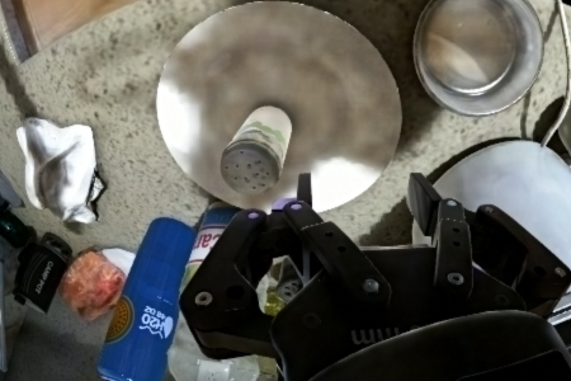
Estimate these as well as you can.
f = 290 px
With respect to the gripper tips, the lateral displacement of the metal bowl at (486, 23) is 13cm to the right.
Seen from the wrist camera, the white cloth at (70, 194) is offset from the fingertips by 37cm to the left.
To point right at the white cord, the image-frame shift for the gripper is up.
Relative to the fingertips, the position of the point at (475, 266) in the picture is lower.
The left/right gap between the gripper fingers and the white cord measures 20cm to the right.
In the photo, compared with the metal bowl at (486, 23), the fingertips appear lower.
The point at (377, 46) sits 14cm from the gripper's fingertips.
